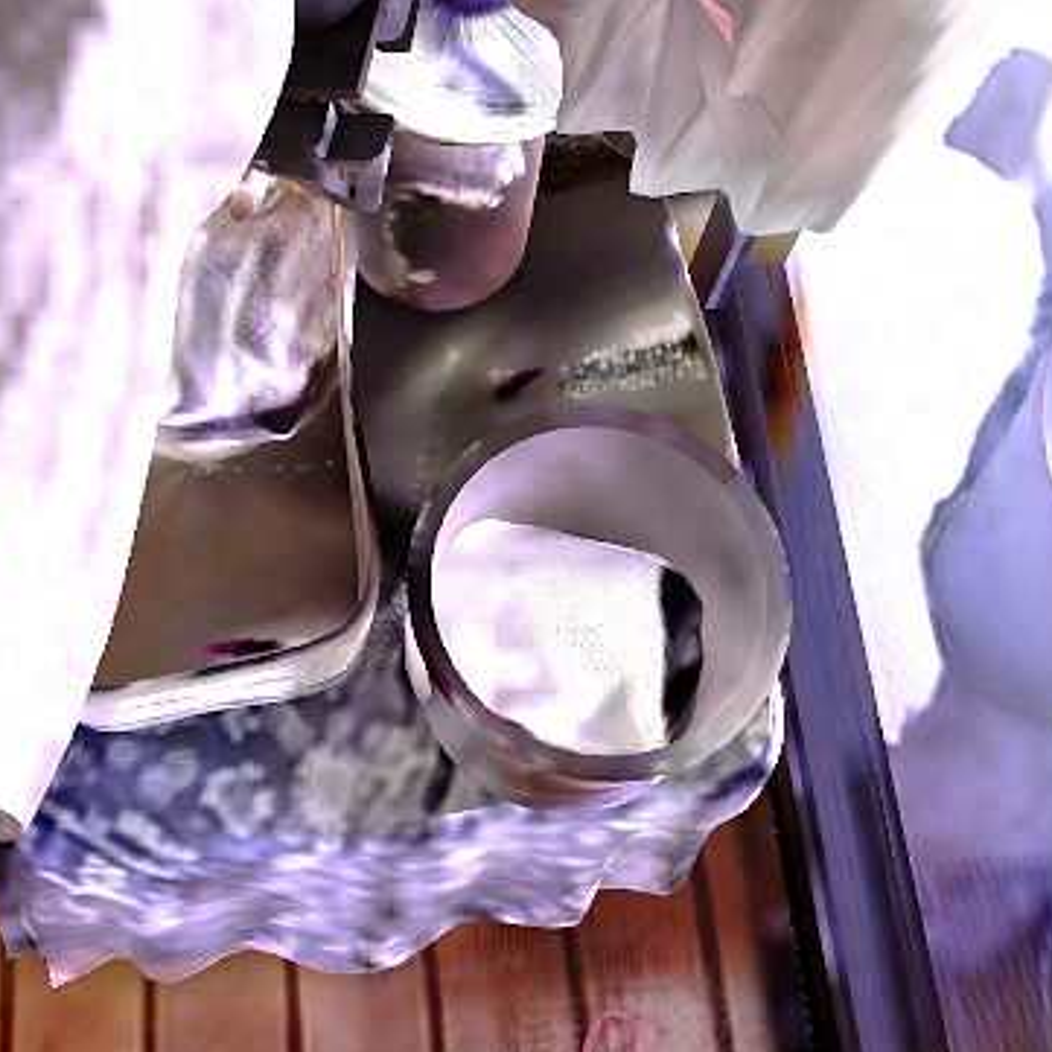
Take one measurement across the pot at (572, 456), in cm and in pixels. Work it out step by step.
True size ≈ 20.5 cm
Edges: (568, 405), (631, 798)
Size in pixels = √((631 - 568)² + (798 - 405)²) = 398 px
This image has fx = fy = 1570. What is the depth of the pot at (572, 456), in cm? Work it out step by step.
Depth = focal length · true size / size in pixels = 1570 · 20.5 / 398 = 80.9 cm
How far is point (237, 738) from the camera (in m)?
0.902
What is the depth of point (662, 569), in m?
0.843
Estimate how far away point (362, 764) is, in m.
0.897
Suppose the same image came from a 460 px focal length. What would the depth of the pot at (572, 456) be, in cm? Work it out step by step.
Depth = focal length · true size / size in pixels = 460 · 20.5 / 398 = 23.7 cm
